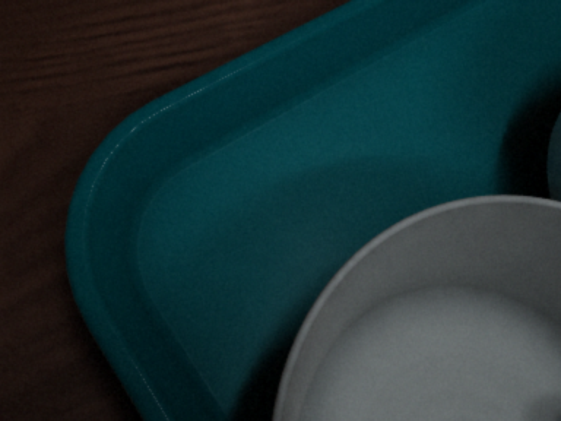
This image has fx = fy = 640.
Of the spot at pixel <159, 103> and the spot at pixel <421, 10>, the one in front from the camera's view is the spot at pixel <159, 103>.
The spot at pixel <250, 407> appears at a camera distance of seventeen centimetres.
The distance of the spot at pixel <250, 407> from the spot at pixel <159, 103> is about nine centimetres.
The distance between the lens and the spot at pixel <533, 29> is twenty-four centimetres.
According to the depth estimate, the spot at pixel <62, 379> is seventeen centimetres from the camera.
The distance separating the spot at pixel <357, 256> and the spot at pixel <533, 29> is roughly fifteen centimetres.
